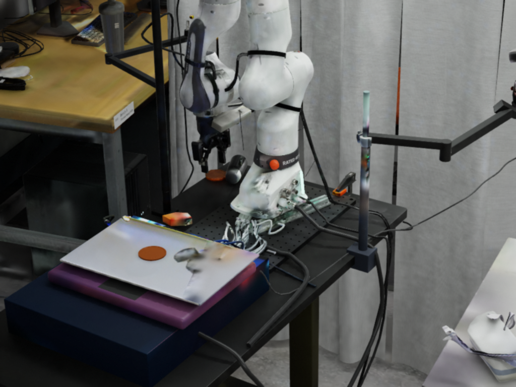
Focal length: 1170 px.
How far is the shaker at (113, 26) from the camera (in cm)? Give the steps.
Real span: about 8.4 cm
Endpoints: (102, 26), (123, 26)
Span in pixels = 123 - 102 = 21 px
Distance = focal length * real span / span in pixels = 1170 * 8.4 / 21 = 468.0 cm
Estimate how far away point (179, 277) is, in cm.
266.9
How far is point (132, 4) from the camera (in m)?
5.180
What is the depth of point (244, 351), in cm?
264.7
